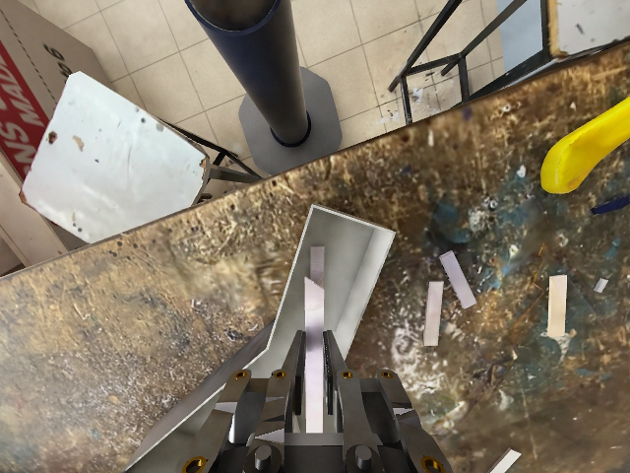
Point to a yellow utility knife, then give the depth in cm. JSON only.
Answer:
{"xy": [556, 166], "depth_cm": 18.8}

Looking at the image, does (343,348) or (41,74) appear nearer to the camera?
(343,348)

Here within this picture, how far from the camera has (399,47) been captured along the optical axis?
40.31 inches

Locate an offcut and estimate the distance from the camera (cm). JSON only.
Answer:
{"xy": [554, 306], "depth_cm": 22.7}

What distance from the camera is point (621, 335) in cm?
23.6

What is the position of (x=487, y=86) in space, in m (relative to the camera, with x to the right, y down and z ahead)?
(0.438, -0.380, 0.521)

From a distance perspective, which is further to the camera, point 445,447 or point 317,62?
point 317,62

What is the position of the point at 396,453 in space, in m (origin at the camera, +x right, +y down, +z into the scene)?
(0.026, 0.070, 0.066)

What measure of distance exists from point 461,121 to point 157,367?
433mm

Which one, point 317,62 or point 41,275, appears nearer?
point 41,275

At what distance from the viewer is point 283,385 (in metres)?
0.093

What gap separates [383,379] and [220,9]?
1.626 feet

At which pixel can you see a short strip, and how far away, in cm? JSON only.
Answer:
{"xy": [435, 306], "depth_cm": 22.9}

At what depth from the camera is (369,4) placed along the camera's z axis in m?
0.991

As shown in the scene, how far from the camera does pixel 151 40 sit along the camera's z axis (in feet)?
3.391

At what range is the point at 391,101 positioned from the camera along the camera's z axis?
1.070 metres

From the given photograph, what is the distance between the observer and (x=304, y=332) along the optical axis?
6.62 inches

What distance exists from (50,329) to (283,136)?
0.919 m

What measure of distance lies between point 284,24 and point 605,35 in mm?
567

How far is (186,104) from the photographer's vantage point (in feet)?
3.568

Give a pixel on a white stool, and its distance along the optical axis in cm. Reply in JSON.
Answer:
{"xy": [84, 188], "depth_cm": 42.4}
